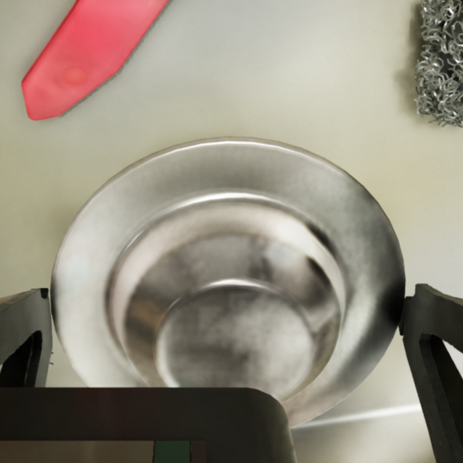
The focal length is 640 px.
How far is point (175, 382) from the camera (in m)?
0.146
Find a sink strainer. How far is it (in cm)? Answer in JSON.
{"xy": [290, 284], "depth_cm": 13.8}
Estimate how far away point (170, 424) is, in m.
0.071
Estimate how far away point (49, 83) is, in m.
0.244
